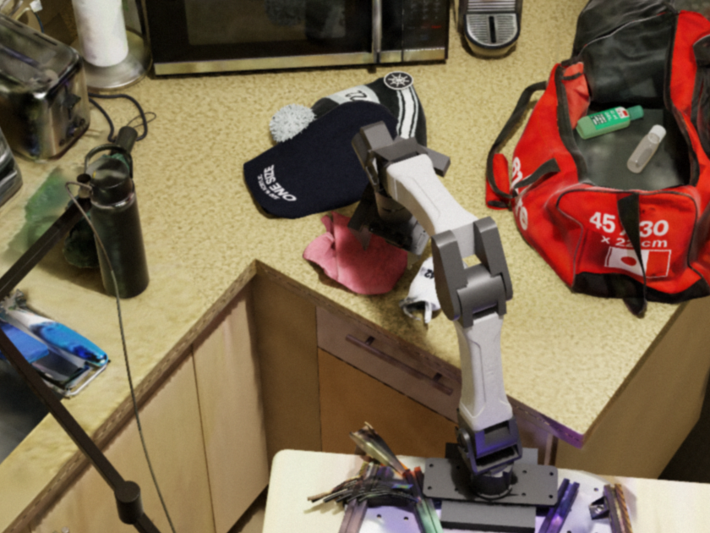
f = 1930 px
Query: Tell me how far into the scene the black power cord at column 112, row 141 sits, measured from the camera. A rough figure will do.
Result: ~3.2 metres
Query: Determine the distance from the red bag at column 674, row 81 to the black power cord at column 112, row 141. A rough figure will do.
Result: ~0.9 metres
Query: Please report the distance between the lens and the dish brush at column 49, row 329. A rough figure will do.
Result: ~2.9 metres
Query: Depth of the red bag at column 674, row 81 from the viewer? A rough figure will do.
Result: ~3.1 metres
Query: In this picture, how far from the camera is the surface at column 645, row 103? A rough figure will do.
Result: ~3.3 metres
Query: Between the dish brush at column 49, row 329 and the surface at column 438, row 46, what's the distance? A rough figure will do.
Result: ~0.9 metres
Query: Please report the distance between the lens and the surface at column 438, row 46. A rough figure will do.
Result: ~3.3 metres
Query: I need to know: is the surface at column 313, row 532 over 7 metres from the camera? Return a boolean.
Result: False
